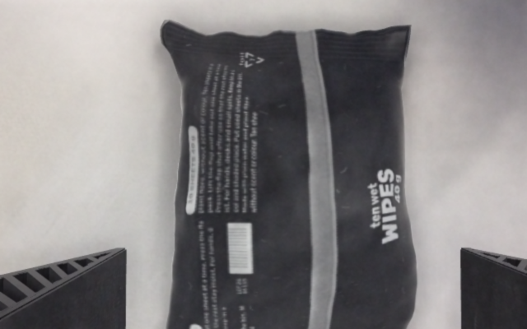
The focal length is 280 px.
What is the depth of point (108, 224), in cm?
11.1
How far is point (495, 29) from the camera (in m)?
0.11
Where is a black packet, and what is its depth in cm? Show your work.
Location: (328, 173)
Edges: (177, 176), (404, 172)
Apparent size = √((404 - 177)² + (176 - 172)²) = 227 px
True size ≈ 7.1 cm
Distance = focal length × true size / apparent size = 280 × 7.1 / 227 = 8.8 cm
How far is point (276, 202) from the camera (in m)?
0.08
